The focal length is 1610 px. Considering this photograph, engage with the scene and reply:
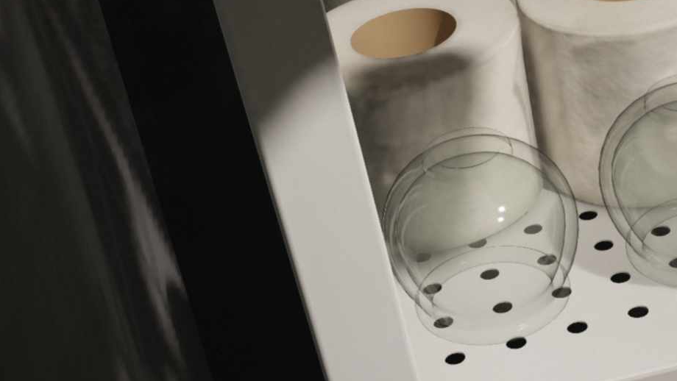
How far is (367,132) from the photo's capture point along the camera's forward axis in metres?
0.679

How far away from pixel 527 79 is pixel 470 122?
0.045 metres

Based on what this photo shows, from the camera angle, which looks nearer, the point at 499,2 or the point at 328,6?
the point at 499,2

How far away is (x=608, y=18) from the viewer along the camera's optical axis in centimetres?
66.9

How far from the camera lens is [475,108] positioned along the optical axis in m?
0.675

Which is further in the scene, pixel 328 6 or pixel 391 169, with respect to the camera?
pixel 328 6

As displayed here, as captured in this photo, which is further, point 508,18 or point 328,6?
point 328,6

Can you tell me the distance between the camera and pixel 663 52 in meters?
0.661

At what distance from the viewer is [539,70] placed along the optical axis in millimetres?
697

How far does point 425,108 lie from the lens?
668 mm

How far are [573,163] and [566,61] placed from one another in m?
0.052

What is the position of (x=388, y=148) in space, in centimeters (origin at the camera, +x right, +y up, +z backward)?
(2.1, 1.8, -67.9)

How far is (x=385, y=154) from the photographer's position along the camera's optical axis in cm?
68.1

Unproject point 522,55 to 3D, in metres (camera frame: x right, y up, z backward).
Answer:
(0.080, 0.059, -0.699)

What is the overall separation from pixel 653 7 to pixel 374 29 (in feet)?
0.419

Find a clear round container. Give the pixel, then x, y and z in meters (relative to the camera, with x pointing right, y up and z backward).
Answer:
[468,187], at (0.050, 0.001, -0.616)

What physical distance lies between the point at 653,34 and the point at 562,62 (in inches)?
1.66

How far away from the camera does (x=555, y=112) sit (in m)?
0.701
